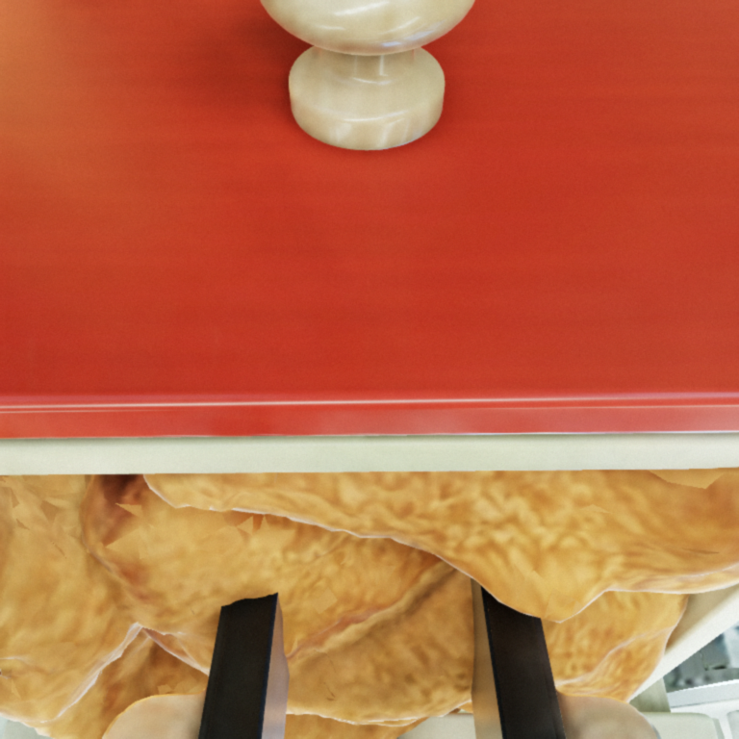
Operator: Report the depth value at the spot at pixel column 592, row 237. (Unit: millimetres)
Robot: Around 71 mm.
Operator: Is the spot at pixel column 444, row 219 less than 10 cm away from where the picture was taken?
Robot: Yes.
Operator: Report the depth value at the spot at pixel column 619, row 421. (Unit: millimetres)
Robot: Around 62 mm.
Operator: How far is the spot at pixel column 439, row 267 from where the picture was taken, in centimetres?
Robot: Around 6.8 cm.
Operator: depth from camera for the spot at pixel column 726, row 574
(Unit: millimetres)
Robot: Around 82 mm.
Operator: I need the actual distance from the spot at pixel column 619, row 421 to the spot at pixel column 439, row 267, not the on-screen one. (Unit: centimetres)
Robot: Around 2.2 cm.
